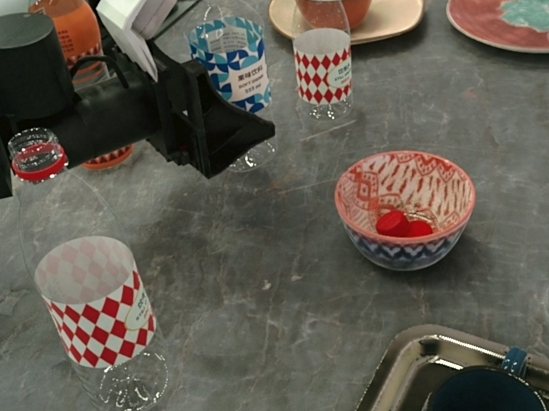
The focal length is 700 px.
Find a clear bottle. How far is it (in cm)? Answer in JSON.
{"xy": [103, 324], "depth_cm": 43.8}
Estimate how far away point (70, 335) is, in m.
0.450
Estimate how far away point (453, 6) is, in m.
0.915
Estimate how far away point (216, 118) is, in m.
0.585
